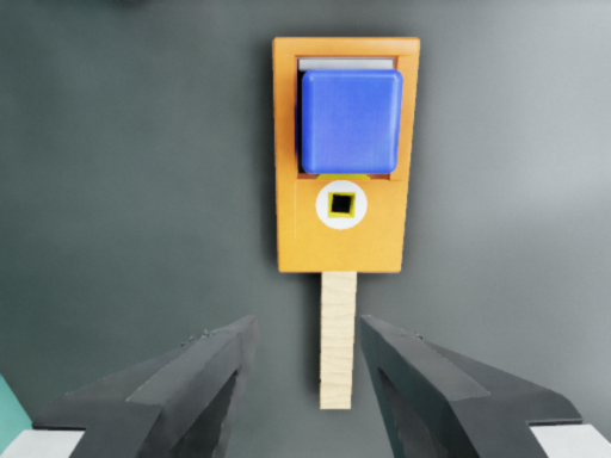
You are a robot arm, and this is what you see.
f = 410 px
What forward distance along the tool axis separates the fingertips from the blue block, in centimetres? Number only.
3.4
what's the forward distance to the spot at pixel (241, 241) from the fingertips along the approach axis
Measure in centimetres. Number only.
7.2
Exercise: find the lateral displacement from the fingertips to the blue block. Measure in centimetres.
right by 2.5
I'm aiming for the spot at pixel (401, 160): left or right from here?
right
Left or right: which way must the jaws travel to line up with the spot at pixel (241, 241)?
left
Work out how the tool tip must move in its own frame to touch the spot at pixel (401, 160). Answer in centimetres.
right by 4.5, up by 5.0, forward by 5.9
